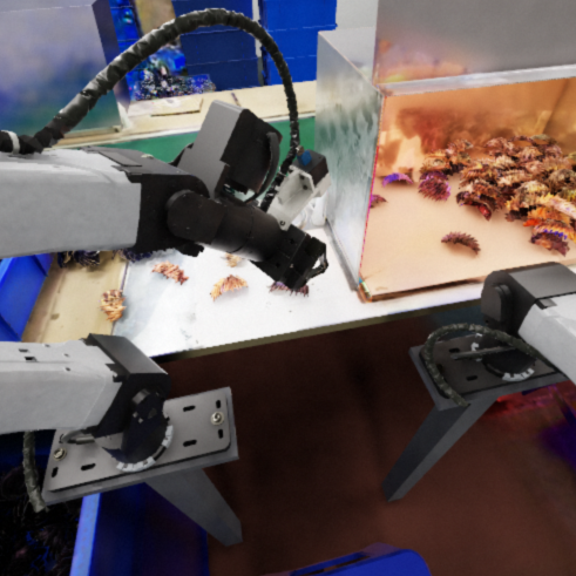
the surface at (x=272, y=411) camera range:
121.3 cm
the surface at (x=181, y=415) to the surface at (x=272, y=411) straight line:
83.6 cm
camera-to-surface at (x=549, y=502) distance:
102.8 cm
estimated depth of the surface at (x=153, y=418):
33.8 cm
